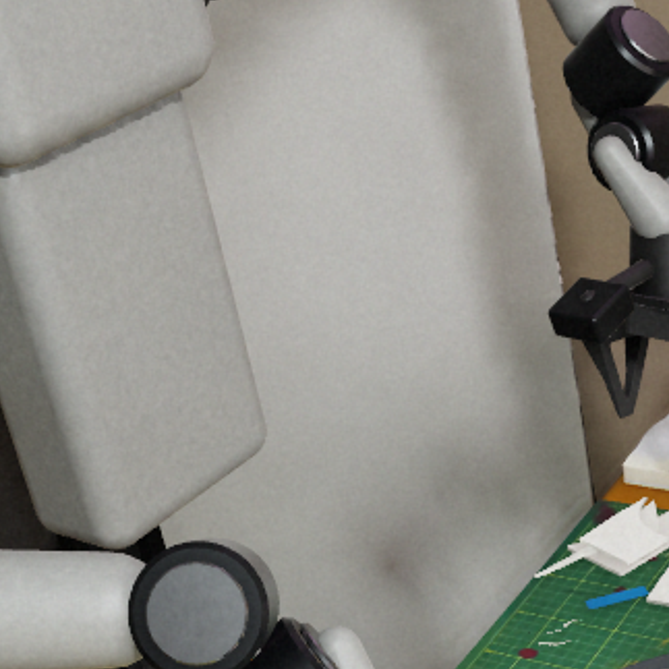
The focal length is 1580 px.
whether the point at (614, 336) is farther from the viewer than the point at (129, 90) yep
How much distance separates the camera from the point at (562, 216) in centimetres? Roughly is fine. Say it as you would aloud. one hundred seventy-two centimetres
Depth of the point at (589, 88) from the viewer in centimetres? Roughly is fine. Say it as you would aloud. one hundred ten centimetres
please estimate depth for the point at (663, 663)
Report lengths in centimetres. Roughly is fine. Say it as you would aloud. one hundred five centimetres
